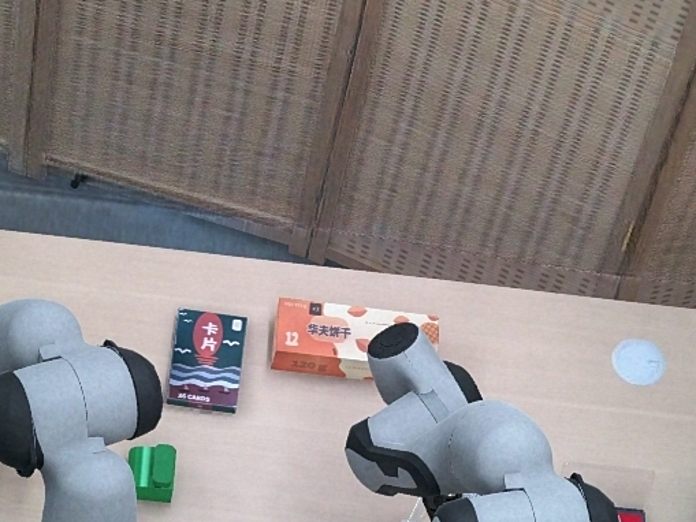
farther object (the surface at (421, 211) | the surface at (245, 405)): the surface at (421, 211)
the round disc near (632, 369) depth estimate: 4.59 metres
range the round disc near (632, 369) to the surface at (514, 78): 0.55 metres
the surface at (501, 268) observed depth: 5.29 metres
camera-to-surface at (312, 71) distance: 5.08 metres
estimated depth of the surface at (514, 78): 4.90 metres
